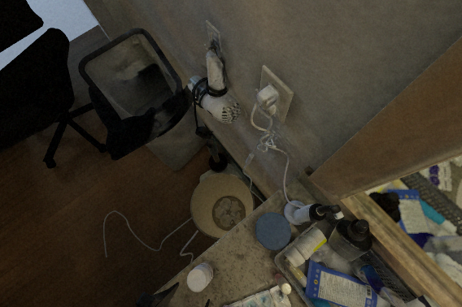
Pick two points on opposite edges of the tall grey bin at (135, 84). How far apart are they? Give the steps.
Real span ≈ 62.7 cm
Edge pixels: (119, 36), (163, 163)
Span in pixels = sqrt((163 - 119)^2 + (163 - 36)^2) = 134 px
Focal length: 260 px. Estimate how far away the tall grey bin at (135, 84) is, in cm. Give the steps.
Depth = focal length * real span / span in pixels = 260 * 62.7 / 134 = 121.7 cm
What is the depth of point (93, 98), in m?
0.971
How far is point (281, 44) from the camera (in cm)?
34.1
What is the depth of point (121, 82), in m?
1.181
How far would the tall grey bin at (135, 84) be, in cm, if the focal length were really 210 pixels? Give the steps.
Depth = focal length * real span / span in pixels = 210 * 62.7 / 134 = 98.3 cm
